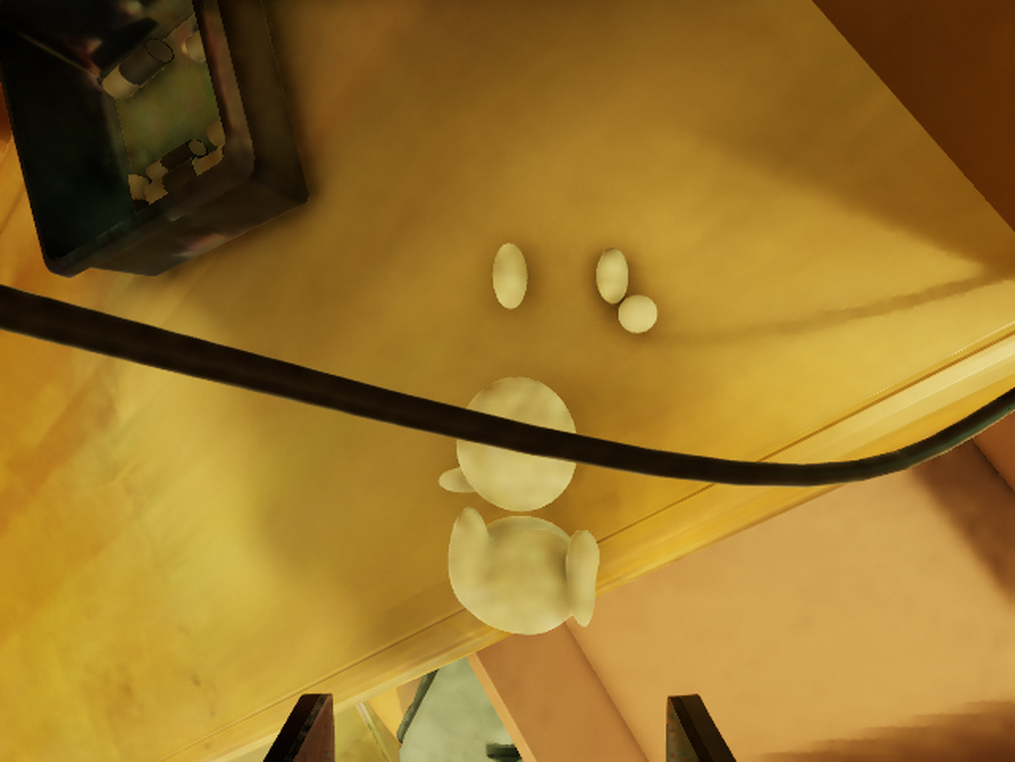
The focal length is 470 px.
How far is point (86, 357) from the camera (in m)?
0.360
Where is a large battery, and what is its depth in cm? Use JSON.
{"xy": [127, 80], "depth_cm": 28.7}
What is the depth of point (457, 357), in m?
0.230
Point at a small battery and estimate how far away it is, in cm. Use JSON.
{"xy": [164, 165], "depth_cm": 28.3}
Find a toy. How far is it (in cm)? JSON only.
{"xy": [503, 594], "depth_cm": 14.5}
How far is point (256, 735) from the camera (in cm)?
32.2
